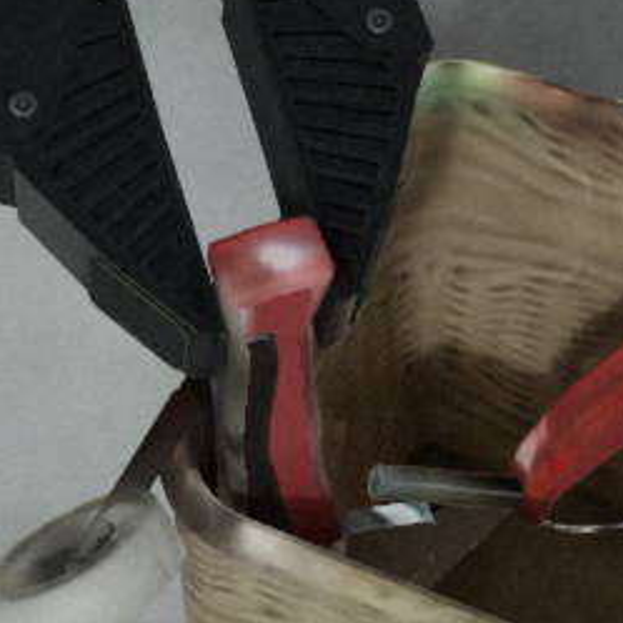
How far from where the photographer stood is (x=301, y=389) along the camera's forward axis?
1.331ft

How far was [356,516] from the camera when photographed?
46.6 centimetres

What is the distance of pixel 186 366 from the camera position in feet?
1.32

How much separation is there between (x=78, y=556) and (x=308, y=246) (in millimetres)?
70

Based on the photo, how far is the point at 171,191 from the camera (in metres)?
0.39

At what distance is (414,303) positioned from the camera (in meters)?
0.54

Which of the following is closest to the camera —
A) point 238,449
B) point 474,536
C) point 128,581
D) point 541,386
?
point 128,581

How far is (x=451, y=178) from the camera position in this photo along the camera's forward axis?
1.650 ft

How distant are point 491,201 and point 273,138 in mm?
110

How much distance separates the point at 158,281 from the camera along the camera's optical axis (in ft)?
1.26

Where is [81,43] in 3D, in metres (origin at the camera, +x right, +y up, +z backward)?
(-0.039, 0.045, -0.394)

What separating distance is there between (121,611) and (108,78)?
9.0cm

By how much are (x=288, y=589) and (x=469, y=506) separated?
5.5cm

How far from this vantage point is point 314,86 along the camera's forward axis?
0.40m

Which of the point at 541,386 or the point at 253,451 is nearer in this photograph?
the point at 253,451

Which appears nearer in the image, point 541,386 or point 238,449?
point 238,449

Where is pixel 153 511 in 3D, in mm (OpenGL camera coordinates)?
(-27, -34, -398)

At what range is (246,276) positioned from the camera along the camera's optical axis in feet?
1.23

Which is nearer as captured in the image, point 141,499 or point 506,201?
point 141,499

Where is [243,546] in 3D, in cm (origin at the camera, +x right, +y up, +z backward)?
(-1.2, -4.2, -41.9)

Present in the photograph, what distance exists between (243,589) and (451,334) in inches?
5.25

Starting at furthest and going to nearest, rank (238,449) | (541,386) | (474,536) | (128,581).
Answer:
(541,386) > (474,536) > (238,449) > (128,581)

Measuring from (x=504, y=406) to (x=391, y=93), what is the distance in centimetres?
18.5
